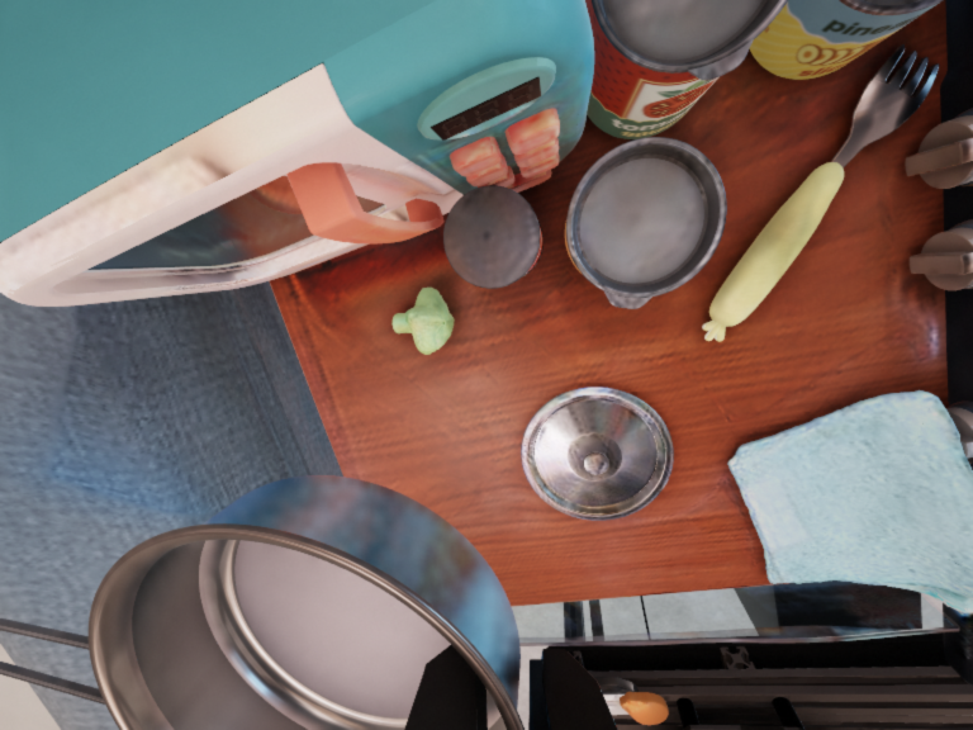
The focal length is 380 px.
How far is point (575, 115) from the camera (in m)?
0.139
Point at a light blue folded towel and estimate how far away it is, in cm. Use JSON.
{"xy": [903, 482], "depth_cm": 21.1}
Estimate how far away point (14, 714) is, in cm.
43.0
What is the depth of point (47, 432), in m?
0.231
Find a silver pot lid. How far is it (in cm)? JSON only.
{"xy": [594, 474], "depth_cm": 25.3}
